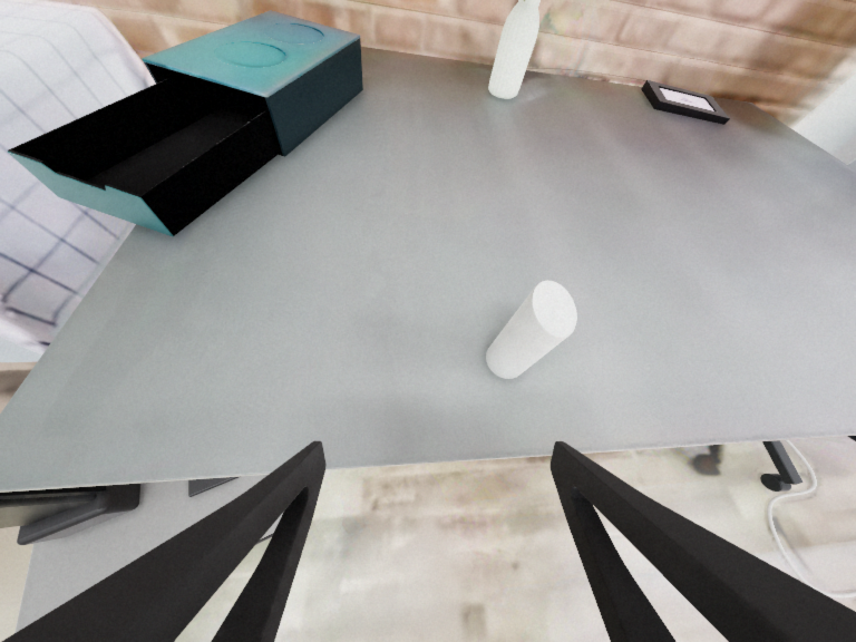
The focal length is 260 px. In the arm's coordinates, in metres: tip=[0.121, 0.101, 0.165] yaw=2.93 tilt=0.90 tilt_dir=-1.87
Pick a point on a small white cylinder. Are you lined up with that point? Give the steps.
Small white cylinder: pixel (543, 323)
Going straight down, the gripper lands at: (417, 463)
Gap right in the image ~ 0.064 m
Gap up in the image ~ 0.068 m
Image right, in the arm's axes = (cos(yaw), sin(yaw)) = (cos(2.93), sin(2.93)) = (-0.978, 0.210)
Image up, in the arm's axes = (-sin(yaw), cos(yaw)) = (-0.210, -0.978)
Move = gap right * image right + gap up * image up = 0.064 * (-0.978, 0.210) + 0.068 * (-0.210, -0.978) = (-0.077, -0.053) m
Goal = tip + move = (0.121, 0.101) + (-0.077, -0.053) = (0.044, 0.048) m
Distance to move = sqrt((-0.077)**2 + (-0.053)**2) = 0.093 m
Lined up (within 0.02 m)? 0.093 >= 0.02, so no
